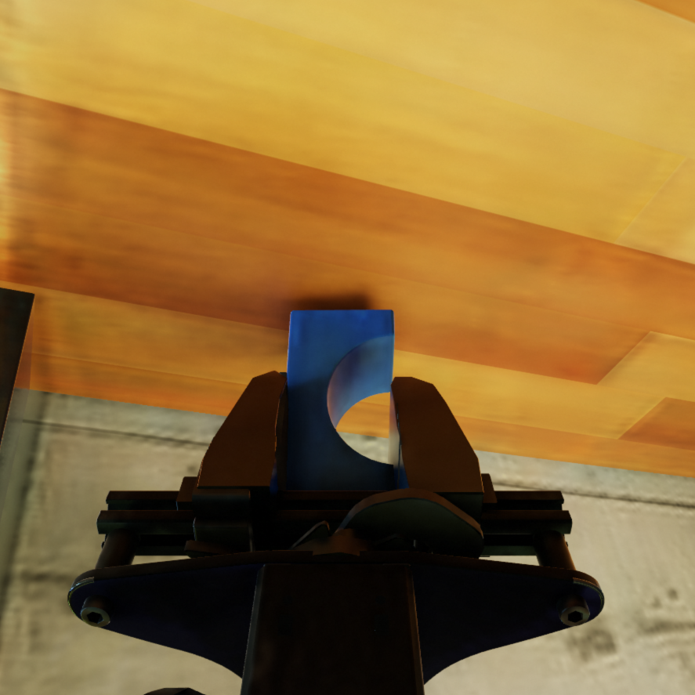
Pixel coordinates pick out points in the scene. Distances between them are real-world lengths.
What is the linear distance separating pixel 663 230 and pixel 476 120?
0.071 m

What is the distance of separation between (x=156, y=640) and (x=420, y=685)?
0.059 m

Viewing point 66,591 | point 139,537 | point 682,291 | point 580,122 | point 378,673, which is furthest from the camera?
point 682,291

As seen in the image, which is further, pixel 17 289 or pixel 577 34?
pixel 17 289

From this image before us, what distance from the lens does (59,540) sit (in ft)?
0.689

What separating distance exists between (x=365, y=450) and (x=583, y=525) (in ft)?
0.305

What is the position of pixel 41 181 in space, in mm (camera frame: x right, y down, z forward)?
(-74, -40, 177)

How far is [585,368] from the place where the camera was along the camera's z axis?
0.255 meters

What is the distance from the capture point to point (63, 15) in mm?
148

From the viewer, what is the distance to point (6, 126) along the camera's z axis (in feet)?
0.542

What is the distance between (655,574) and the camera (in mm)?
283

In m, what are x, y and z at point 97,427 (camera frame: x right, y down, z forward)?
(-0.081, 0.026, 0.237)

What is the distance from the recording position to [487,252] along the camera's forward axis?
0.684 ft

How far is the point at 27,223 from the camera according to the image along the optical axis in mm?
186

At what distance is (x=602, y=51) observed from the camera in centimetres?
16.4

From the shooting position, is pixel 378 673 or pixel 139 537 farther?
pixel 139 537

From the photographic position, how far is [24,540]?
206mm

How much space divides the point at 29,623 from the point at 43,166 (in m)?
0.119

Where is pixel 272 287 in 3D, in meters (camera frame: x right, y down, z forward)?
(-0.022, -0.017, 0.211)

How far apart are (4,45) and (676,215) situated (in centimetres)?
17.2

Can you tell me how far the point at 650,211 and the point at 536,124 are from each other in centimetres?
4.8

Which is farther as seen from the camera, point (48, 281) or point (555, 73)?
point (48, 281)

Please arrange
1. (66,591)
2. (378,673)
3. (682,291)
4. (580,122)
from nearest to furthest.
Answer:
(378,673)
(580,122)
(66,591)
(682,291)
